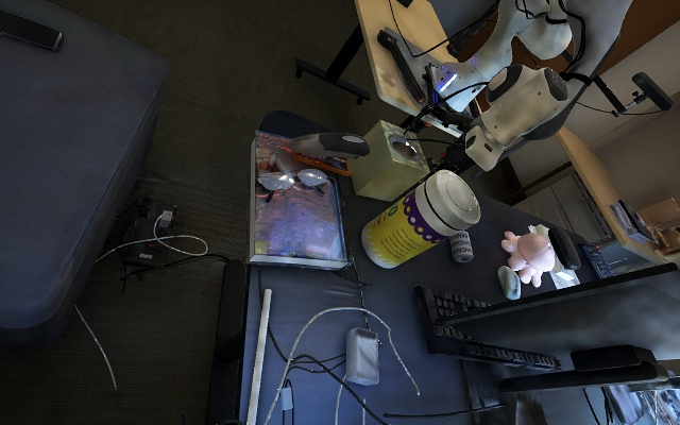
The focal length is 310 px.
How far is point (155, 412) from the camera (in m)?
0.894
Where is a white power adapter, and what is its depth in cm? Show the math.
Location: (368, 361)
Opposite edges: (346, 356), (377, 356)
Span in pixels = 377 - 346 = 31 px
Physical span ≈ 4.9 cm
Depth = focal length * physical span / span in pixels = 310 * 4.9 / 31 = 49.0 cm
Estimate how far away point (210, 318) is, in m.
1.092
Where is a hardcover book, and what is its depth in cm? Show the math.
Location: (318, 232)
Opposite edges: (247, 199), (343, 201)
Span in pixels = sqrt((343 - 247)^2 + (201 - 199)^2) = 96 px
Physical span ≈ 17.2 cm
Depth = focal length * physical span / span in pixels = 310 * 17.2 / 96 = 55.5 cm
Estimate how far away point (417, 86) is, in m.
1.090
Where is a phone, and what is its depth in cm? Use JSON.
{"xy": [28, 35], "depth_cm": 75.5}
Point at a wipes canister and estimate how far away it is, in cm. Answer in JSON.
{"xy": [434, 213], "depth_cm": 50.6}
